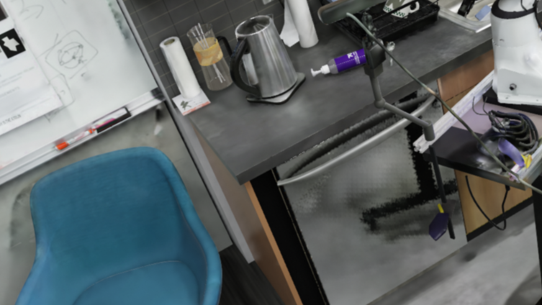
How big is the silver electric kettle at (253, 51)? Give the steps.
Real span ≈ 25.1 cm
Edges: (242, 22), (272, 98)
Apparent span = √((272 - 242)² + (98 - 22)²) = 82 px
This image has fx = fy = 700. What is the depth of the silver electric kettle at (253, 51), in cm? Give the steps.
Distance from the camera = focal length × real span / apparent span = 700 × 25.1 / 82 = 214.3 cm
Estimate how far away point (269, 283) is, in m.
2.890
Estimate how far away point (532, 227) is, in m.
2.687
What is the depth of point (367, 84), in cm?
216.1
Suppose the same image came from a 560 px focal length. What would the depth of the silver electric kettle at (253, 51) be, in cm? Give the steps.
Distance from the camera = focal length × real span / apparent span = 560 × 25.1 / 82 = 171.4 cm
